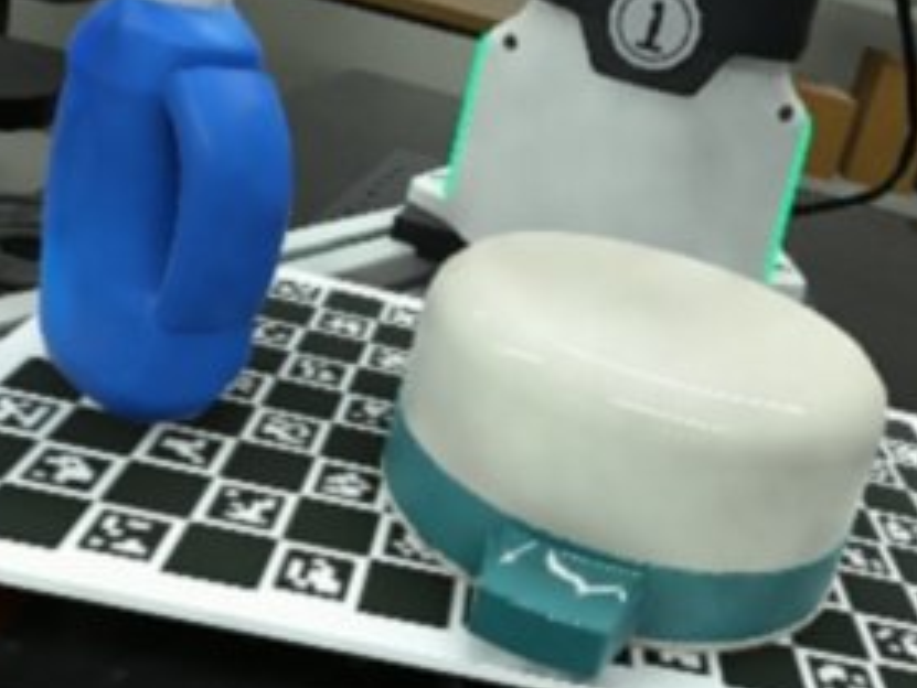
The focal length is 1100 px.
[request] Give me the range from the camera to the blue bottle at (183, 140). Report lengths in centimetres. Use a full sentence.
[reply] Relative to the camera, the blue bottle at (183, 140) sits at a depth of 24 centimetres.
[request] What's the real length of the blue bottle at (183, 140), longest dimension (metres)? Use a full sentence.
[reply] Lengthwise, the blue bottle at (183, 140) comes in at around 0.10 metres.
